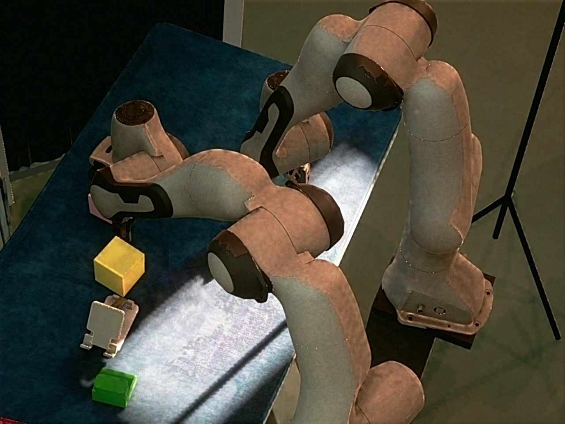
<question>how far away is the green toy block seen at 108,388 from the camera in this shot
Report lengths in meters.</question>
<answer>2.27</answer>
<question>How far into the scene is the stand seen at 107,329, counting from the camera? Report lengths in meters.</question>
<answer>2.35</answer>
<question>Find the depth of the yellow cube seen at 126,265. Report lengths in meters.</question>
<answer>2.41</answer>
